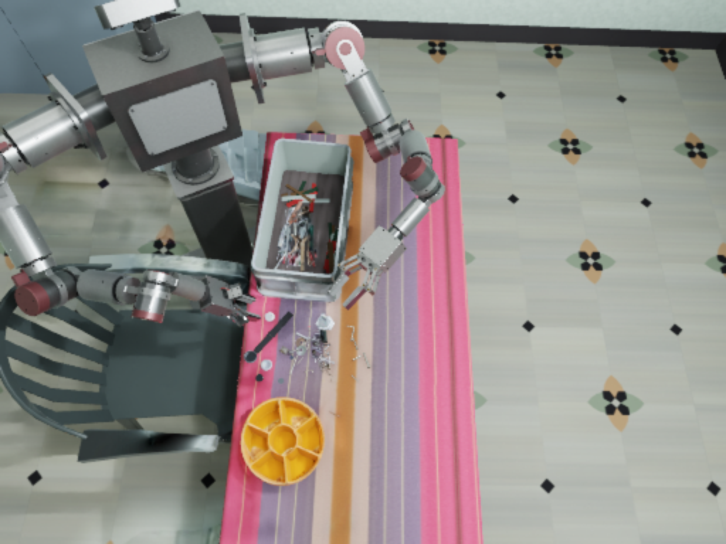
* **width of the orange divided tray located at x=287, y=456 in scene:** 21 centimetres
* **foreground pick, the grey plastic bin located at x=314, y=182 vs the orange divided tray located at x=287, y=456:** The orange divided tray
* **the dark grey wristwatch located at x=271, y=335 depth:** 162 centimetres
